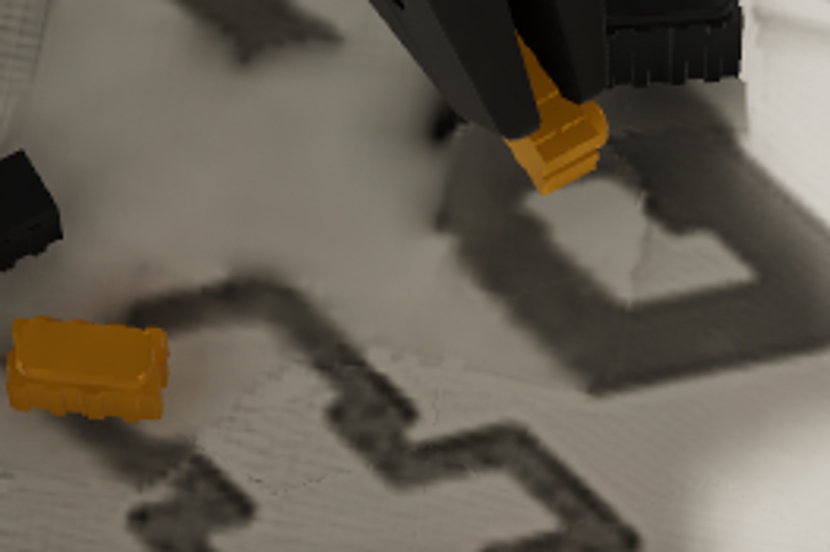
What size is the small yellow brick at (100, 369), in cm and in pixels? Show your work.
Physical size ≈ 1.5 cm
Opposite edges: (6, 361), (166, 376)
Apparent size = √((166 − 6)² + (376 − 361)²) = 161 px
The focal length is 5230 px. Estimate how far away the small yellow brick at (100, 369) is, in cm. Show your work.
Depth = focal length × physical size ÷ apparent size = 5230 × 1.5 ÷ 161 = 48.7 cm
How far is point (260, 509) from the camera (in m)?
0.501
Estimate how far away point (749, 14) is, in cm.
52.8
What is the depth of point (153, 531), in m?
0.500
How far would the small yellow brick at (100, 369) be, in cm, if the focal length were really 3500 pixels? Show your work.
Depth = focal length × physical size ÷ apparent size = 3500 × 1.5 ÷ 161 = 32.6 cm
